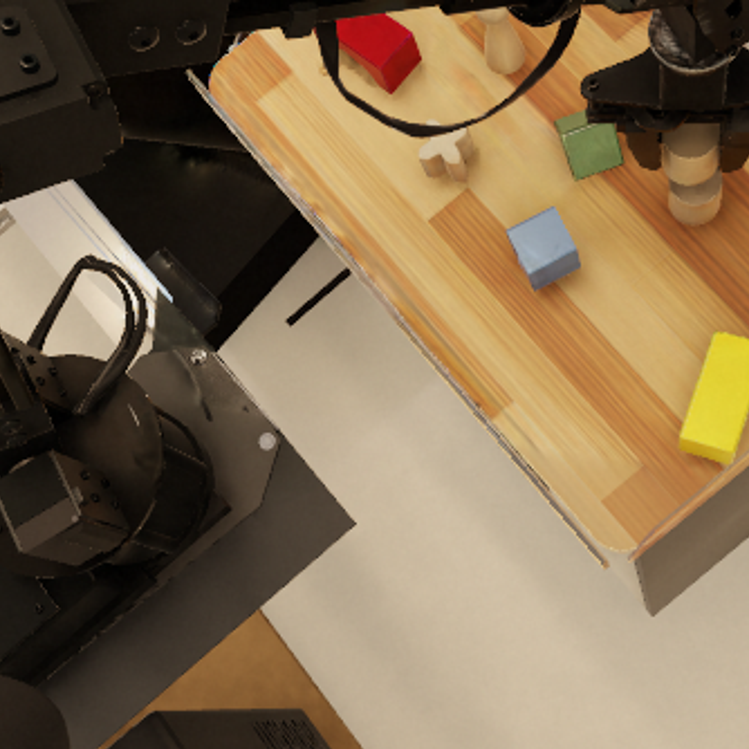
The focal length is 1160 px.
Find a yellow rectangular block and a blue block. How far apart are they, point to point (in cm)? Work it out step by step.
Yellow rectangular block: at (725, 413), depth ≈ 59.2 cm
Blue block: at (546, 229), depth ≈ 62.8 cm
Difference across the image ≈ 13.4 cm
Depth difference = 62.8 − 59.2 = 3.6 cm
Straight-line distance = √(difference across the image² + depth difference²) = √(13.4² + 3.6²) = 13.9 cm
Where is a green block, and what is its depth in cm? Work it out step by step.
Pixel: (584, 153)
Edges: (579, 112), (601, 172)
Size in pixels = √((601 − 579)² + (172 − 112)²) = 64 px
True size ≈ 3.7 cm
Distance = focal length × true size ÷ size in pixels = 1160 × 3.7 ÷ 64 = 67.1 cm
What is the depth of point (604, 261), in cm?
65.0
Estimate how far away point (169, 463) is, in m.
0.58
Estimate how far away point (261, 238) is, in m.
1.19
